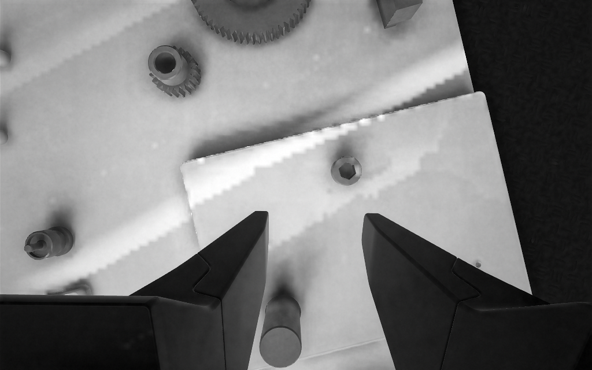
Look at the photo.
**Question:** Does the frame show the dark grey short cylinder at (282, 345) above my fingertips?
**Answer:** No.

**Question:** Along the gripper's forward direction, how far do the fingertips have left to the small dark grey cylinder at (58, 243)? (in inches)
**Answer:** The approach-axis offset between the TCP and the small dark grey cylinder at (58, 243) is 2 in.

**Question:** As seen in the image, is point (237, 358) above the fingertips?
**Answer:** No.

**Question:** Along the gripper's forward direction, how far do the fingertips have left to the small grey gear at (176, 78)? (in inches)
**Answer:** The approach-axis offset between the TCP and the small grey gear at (176, 78) is 3 in.

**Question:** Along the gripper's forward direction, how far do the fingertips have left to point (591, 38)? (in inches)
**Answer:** The approach-axis offset between the TCP and point (591, 38) is 4 in.

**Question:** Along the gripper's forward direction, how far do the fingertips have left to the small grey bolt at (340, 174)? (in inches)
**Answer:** The approach-axis offset between the TCP and the small grey bolt at (340, 174) is 2 in.

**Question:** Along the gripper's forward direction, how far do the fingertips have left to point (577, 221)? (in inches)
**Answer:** The approach-axis offset between the TCP and point (577, 221) is 3 in.

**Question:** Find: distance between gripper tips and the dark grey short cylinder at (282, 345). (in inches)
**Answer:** The distance separating the dark grey short cylinder at (282, 345) from the fingertips is 2 in.

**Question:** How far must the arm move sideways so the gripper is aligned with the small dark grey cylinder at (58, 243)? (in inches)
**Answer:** Relative to the jaws, the side-to-side position of the small dark grey cylinder at (58, 243) is 5 in to the left.

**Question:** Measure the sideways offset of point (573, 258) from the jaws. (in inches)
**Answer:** With respect to the gripper tips, the lateral displacement of point (573, 258) is 6 in to the right.

